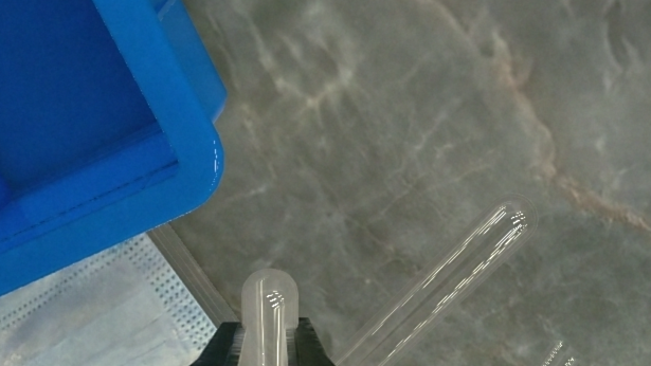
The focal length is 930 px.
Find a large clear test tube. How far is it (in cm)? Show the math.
Position in the image: (492, 222)
Endpoints: (421, 270), (455, 306)
Size in the image = sqrt((455 - 421)**2 + (306 - 270)**2) = 50 px
Real size ~ 1.7 cm
Depth = focal length * real size / size in the image = 930 * 1.7 / 50 = 31.6 cm
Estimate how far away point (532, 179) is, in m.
0.323
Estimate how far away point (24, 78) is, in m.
0.305
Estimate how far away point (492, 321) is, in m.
0.347
